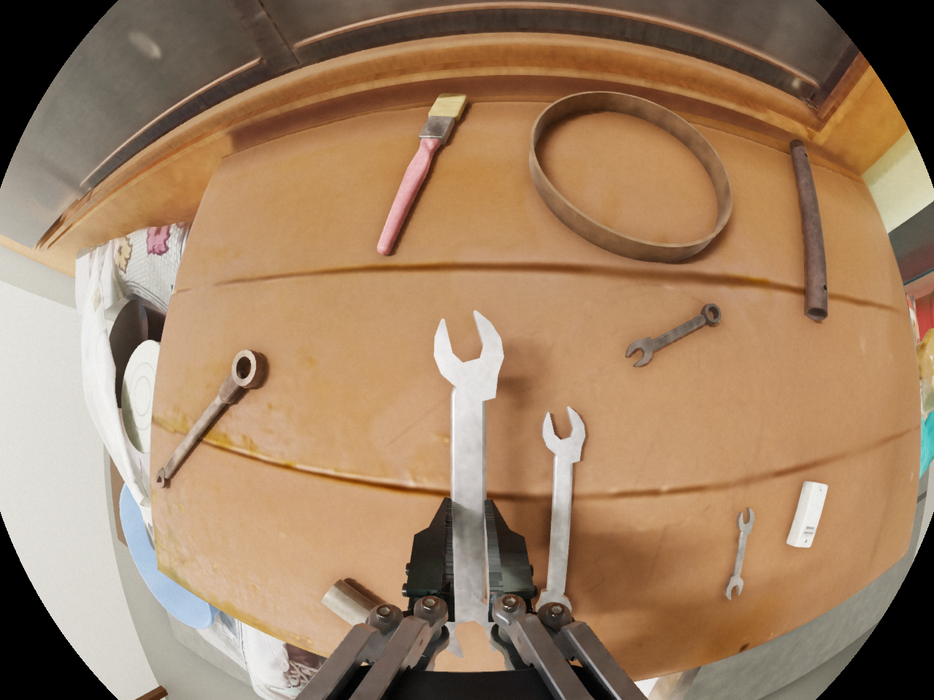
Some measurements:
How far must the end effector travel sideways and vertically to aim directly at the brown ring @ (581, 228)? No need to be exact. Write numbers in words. right three inches / up five inches
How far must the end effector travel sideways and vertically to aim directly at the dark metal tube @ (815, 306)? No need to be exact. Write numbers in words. right ten inches / up four inches
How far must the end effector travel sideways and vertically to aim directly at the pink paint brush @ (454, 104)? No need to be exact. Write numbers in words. left zero inches / up ten inches
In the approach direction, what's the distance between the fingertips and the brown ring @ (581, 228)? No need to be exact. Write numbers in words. three inches
